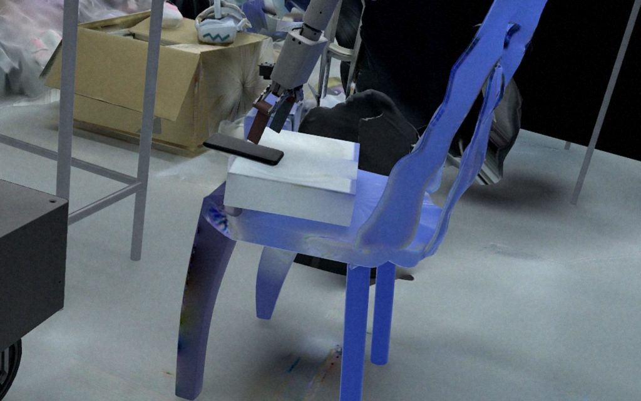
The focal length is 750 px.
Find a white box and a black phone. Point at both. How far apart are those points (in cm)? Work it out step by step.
White box: at (308, 194), depth ~ 120.0 cm
Black phone: at (220, 143), depth ~ 128.9 cm
Offset across the image ~ 17.8 cm
Depth offset = 128.9 - 120.0 = 8.9 cm
Straight-line distance = sqrt(offset across the image**2 + depth offset**2) = sqrt(17.8**2 + 8.9**2) = 19.9 cm
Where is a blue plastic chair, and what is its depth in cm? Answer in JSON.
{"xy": [378, 229], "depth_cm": 117.2}
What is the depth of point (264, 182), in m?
1.197
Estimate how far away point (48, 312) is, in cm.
121.7
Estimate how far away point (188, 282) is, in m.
1.306
